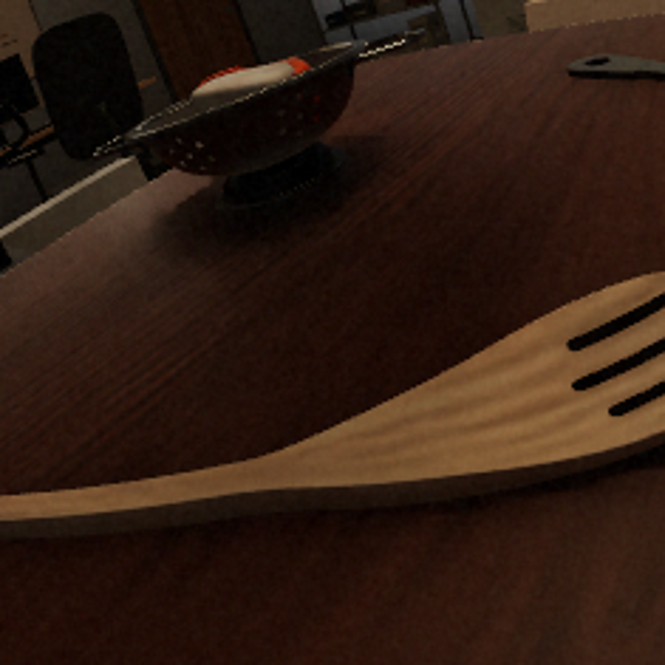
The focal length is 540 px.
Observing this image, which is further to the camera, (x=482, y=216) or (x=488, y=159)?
(x=488, y=159)

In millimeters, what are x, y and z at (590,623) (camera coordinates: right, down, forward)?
(27, 33, 48)

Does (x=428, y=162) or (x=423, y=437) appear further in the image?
(x=428, y=162)

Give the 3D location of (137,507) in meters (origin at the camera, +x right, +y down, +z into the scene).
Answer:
(-0.029, 0.028, 0.076)

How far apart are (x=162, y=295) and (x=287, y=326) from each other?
0.172 feet

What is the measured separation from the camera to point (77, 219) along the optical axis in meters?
0.473

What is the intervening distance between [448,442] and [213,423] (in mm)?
46

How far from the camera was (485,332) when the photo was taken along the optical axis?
92 mm

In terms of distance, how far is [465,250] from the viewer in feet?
0.380

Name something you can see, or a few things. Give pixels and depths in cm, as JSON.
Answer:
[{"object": "wooden slotted spoon", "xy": [493, 414], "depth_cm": 7.2}, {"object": "silver colander", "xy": [253, 123], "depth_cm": 15.1}]

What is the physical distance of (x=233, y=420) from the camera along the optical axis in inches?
3.79

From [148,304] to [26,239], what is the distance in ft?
1.240

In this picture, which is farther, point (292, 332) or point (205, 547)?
point (292, 332)

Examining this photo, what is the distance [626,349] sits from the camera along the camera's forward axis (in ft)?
0.235

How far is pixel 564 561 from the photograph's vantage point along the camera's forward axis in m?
0.055

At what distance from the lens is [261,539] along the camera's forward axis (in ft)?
0.239

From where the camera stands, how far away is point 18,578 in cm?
7.5

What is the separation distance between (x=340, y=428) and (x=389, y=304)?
0.039m
